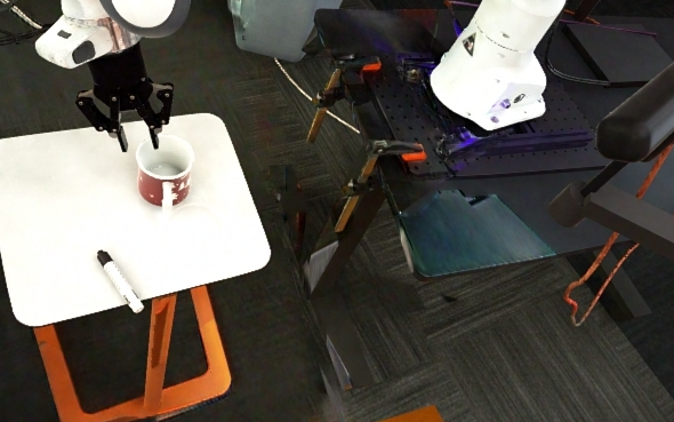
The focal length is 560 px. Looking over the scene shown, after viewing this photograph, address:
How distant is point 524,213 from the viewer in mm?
973

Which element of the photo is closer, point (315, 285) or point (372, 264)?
point (315, 285)

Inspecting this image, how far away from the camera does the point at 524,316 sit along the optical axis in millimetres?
1835

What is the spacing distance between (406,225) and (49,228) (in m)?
0.568

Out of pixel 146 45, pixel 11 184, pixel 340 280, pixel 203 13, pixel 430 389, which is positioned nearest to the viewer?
pixel 11 184

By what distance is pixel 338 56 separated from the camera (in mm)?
1069

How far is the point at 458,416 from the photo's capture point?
5.181 feet

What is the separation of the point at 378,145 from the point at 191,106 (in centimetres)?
121.5

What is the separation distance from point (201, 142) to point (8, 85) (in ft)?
3.660

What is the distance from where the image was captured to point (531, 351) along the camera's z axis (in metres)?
1.767

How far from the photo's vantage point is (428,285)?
5.895ft

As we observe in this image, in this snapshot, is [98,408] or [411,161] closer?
[411,161]

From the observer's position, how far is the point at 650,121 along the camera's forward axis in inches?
13.84

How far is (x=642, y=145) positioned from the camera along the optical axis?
35.0cm

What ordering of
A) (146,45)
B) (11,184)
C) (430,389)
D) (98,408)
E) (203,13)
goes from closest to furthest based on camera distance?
(11,184) → (98,408) → (430,389) → (146,45) → (203,13)

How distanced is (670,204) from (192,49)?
5.457 feet

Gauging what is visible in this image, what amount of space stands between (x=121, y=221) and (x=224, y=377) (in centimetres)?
67.7

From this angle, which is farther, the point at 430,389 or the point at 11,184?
the point at 430,389

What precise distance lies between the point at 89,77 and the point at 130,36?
4.354 feet

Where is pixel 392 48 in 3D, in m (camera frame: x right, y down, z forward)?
(0.112, -0.329, 1.129)

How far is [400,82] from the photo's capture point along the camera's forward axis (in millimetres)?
1055

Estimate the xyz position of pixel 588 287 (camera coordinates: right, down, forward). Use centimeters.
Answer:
(88.1, 26.8, 198.2)

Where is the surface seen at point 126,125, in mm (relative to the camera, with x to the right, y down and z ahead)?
(-394, -160, 1026)
